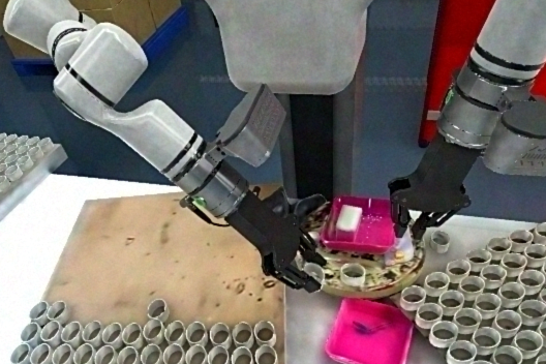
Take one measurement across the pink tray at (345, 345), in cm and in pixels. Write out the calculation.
True size ≈ 10.1 cm
Edge pixels: (334, 322), (408, 349)
Size in pixels = √((408 - 334)² + (349 - 322)²) = 79 px
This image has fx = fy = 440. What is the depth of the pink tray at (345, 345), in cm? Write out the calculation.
Depth = focal length × true size / size in pixels = 440 × 10.1 / 79 = 56.3 cm
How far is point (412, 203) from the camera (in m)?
0.489
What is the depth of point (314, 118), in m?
0.917
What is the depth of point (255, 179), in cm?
215.2
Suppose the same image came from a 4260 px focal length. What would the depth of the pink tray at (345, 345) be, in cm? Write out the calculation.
Depth = focal length × true size / size in pixels = 4260 × 10.1 / 79 = 544.6 cm
